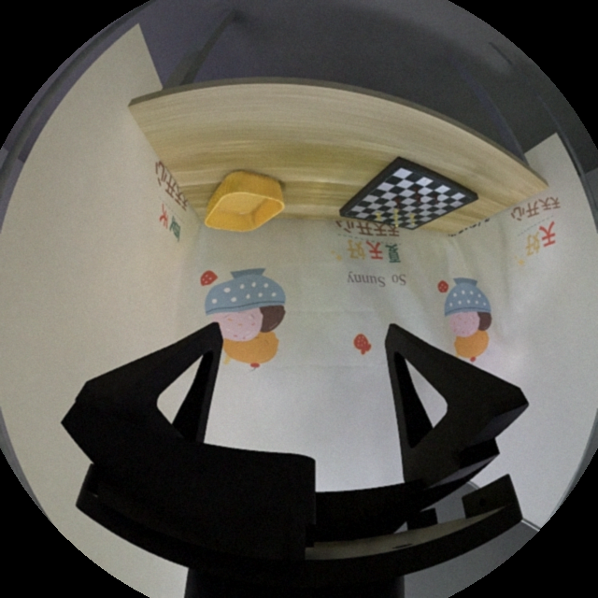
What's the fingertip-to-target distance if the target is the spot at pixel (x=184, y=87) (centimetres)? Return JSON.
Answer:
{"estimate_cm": 41.7}
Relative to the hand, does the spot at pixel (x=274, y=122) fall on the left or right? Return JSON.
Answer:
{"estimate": "left"}
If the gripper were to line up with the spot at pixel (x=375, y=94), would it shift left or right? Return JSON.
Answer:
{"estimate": "right"}
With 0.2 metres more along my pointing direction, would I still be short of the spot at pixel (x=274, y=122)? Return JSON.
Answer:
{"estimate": true}
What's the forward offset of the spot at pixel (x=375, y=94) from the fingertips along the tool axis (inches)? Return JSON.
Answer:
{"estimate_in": 12.3}
